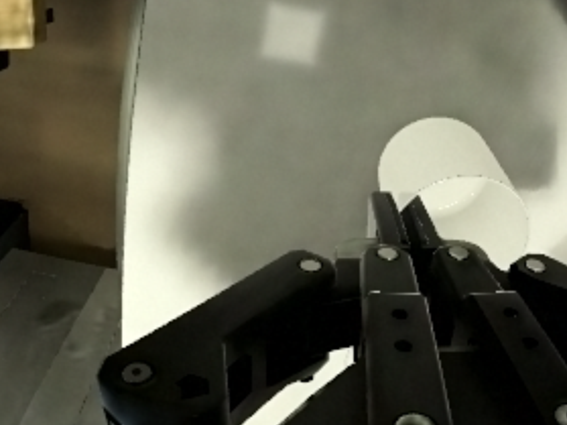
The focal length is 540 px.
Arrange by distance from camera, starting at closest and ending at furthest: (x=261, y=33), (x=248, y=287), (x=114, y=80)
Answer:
1. (x=248, y=287)
2. (x=261, y=33)
3. (x=114, y=80)

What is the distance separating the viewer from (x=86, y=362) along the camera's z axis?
0.886 m

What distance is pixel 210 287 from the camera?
0.227 m

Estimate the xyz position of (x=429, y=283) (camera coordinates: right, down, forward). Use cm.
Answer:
(3.6, 1.7, 12.8)

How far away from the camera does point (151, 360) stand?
0.288 ft

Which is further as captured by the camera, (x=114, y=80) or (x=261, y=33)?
(x=114, y=80)

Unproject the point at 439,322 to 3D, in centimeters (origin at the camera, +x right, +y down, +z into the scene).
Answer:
(3.8, 2.7, 12.5)

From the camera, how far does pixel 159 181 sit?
8.12 inches

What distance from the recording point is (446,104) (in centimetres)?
18.9

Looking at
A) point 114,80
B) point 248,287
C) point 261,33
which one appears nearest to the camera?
point 248,287

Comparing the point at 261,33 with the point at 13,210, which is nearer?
the point at 261,33

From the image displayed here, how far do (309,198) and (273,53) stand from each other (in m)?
0.057

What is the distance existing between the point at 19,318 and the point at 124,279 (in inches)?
34.17

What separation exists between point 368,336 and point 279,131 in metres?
0.118

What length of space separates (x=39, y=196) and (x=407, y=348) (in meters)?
1.301

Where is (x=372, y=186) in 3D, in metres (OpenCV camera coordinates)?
(0.034, -0.010, 0.204)

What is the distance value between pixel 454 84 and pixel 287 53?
61mm

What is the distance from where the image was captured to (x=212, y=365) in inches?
3.46

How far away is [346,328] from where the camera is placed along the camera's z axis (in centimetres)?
12.1

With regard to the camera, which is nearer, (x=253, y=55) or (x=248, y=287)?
(x=248, y=287)

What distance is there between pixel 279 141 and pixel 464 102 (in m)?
0.070

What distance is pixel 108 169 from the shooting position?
1194 mm

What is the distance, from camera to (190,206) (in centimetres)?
21.0
